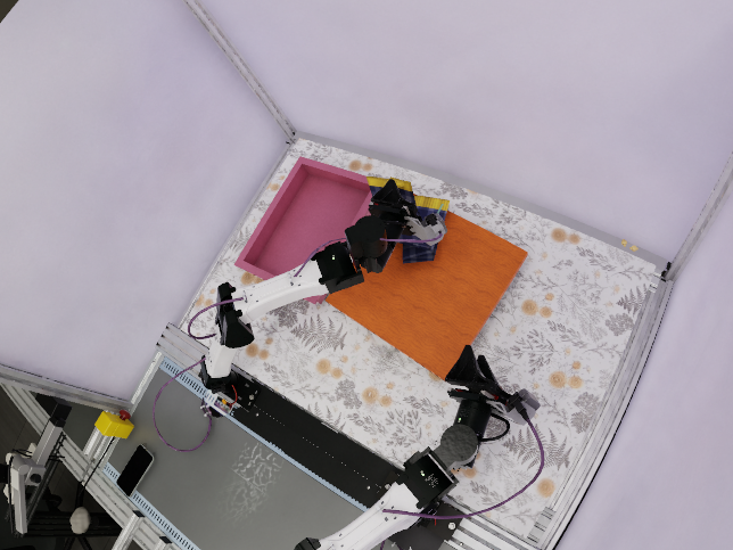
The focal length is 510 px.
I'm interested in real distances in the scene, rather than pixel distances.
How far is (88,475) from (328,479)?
2.712 ft

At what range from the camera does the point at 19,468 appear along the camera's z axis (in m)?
0.972

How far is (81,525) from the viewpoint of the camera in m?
1.306

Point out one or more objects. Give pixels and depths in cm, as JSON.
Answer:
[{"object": "phone", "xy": [137, 462], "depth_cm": 129.2}]

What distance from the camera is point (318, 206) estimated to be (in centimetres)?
145.0

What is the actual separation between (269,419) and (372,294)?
417mm

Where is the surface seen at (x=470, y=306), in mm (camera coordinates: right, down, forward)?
(238, 70, 1141)

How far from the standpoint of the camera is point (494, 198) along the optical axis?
1320mm

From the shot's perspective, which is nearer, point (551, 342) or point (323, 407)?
point (551, 342)

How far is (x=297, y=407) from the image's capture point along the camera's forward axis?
48.89 inches

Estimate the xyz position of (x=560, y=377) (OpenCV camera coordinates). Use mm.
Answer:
(449, 223, 1091)

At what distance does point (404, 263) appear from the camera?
48.38 inches

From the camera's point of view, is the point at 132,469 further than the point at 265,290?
Yes

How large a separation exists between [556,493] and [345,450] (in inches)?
20.04

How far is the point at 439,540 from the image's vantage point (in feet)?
3.333

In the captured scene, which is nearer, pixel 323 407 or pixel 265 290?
pixel 265 290

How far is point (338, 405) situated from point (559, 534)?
617mm

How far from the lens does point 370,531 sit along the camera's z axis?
2.407 ft
